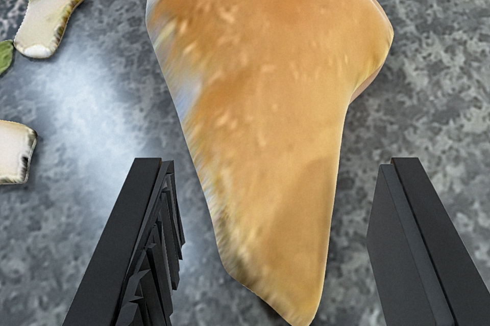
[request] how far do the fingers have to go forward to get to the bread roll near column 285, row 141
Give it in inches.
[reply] Around 1.0 inches.
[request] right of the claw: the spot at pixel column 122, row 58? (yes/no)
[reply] No.
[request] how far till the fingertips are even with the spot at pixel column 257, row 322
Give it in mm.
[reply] Around 12 millimeters.
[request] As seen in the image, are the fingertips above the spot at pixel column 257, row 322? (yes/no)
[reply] Yes.
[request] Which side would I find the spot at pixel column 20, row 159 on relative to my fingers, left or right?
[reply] Left.
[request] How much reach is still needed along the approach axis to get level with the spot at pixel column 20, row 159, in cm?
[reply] Around 6.6 centimeters.
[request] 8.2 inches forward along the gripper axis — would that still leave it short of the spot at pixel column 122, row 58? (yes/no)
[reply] No.
